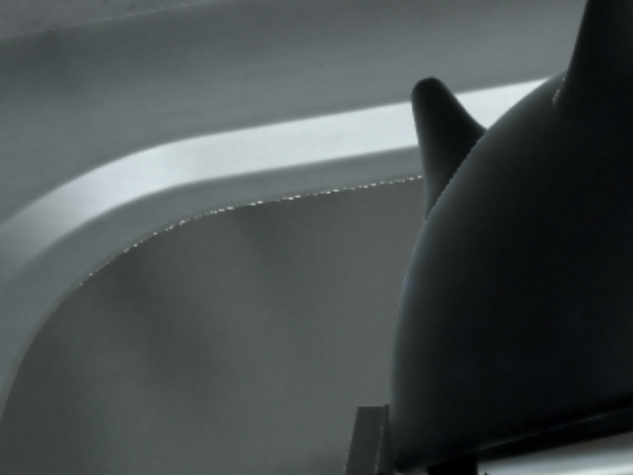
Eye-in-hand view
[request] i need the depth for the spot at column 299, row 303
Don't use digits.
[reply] thirty-three centimetres
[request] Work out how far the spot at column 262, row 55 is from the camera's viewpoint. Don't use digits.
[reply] thirty-four centimetres
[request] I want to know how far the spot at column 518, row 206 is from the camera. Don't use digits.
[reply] fifteen centimetres
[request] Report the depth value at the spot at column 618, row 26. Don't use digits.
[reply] sixteen centimetres
